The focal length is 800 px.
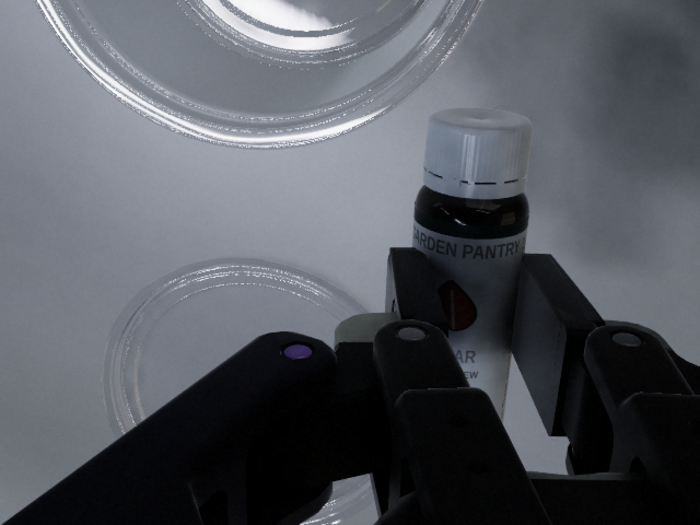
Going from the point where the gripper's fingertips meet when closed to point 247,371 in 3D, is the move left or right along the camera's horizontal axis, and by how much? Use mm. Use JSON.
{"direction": "left", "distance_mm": 40}

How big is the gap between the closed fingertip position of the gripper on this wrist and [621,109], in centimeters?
11.7

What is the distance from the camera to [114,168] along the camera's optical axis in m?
0.29

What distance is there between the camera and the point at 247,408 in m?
0.11

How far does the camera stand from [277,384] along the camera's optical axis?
4.40 inches

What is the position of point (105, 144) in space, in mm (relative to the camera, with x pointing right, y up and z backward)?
(-87, 42, -284)

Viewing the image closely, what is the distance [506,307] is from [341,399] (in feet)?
0.19

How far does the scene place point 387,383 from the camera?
11.5cm

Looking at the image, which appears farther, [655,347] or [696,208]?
[696,208]

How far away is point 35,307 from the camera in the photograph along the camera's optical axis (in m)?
0.32

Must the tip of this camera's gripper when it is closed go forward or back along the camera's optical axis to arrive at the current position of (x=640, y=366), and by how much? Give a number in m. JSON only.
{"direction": "back", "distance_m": 0.053}

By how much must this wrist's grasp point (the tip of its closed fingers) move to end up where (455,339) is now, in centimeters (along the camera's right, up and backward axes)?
(-0.3, -0.9, 0.6)

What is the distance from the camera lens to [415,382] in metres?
0.11

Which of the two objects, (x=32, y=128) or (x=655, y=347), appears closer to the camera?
(x=655, y=347)

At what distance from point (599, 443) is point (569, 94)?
15.4cm

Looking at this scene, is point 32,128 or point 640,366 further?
point 32,128

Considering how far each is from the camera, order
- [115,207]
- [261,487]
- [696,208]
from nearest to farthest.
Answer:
[261,487]
[696,208]
[115,207]

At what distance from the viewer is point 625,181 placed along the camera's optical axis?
0.27m

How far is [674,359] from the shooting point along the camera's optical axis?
5.30 inches

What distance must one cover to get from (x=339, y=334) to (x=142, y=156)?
170 mm

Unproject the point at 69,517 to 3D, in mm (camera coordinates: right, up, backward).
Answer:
(-30, -27, -86)

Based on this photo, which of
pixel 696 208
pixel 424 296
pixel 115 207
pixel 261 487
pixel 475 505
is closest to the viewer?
pixel 475 505

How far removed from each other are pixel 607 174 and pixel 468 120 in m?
0.12

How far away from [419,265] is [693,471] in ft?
0.25

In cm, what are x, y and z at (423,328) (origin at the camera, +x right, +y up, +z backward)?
(1.2, -1.1, -12.8)

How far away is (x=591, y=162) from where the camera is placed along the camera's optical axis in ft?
0.87

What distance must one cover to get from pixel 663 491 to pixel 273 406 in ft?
0.16
